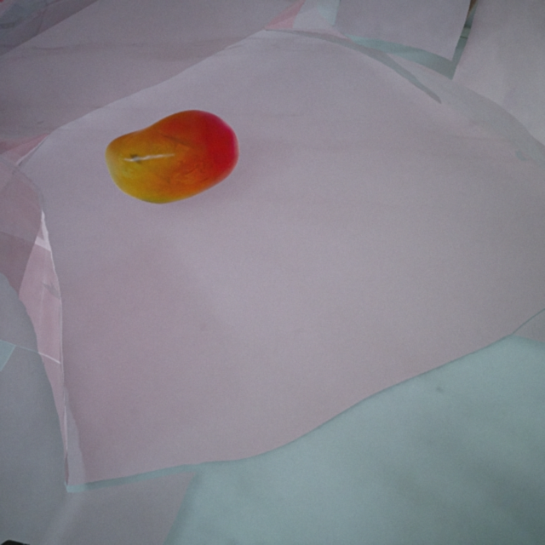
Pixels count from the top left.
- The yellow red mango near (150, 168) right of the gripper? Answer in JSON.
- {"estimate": false}
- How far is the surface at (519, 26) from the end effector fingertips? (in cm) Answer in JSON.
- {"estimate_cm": 22.1}
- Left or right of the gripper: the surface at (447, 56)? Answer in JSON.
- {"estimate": "right"}
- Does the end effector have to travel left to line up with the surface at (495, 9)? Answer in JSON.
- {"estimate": false}
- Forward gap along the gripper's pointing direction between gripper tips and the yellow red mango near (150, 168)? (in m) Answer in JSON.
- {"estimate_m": 0.243}
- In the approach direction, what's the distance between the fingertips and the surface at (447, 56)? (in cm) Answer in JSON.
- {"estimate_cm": 21.3}
